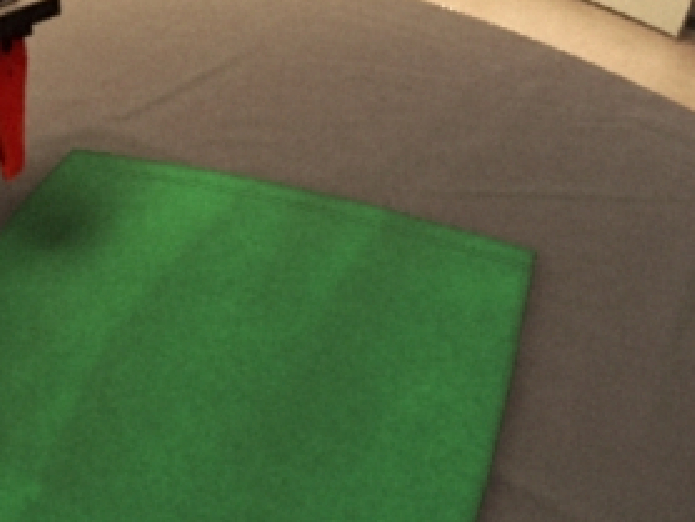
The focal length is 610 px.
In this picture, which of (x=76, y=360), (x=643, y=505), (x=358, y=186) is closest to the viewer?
(x=643, y=505)

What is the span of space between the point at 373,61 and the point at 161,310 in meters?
0.303

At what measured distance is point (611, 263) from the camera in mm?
343

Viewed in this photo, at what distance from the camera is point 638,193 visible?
1.305 feet

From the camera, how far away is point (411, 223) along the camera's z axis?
34.9 centimetres

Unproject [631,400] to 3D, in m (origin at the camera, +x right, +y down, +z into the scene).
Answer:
(0.140, 0.067, 0.273)

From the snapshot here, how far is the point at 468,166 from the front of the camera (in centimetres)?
40.2

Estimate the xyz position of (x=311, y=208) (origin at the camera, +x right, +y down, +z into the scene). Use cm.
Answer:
(-2.1, -3.0, 35.6)

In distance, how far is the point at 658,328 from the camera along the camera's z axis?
1.011 feet

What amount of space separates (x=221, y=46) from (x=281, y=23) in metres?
0.069

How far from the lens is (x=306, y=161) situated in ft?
1.304

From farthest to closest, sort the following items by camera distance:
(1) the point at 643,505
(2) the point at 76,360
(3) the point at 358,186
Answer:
1. (3) the point at 358,186
2. (2) the point at 76,360
3. (1) the point at 643,505

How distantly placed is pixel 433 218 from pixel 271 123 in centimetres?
14.5

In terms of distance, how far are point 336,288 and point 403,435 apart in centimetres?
9.0

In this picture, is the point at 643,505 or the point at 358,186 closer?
the point at 643,505

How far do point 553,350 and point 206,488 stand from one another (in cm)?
18.0

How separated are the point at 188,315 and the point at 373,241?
0.353 ft

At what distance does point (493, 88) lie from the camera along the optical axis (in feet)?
1.593

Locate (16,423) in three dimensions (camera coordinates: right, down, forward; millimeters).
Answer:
(-157, 66, 252)

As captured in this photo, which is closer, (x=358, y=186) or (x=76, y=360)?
(x=76, y=360)

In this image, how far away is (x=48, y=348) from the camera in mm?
282

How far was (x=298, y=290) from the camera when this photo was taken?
0.310 meters
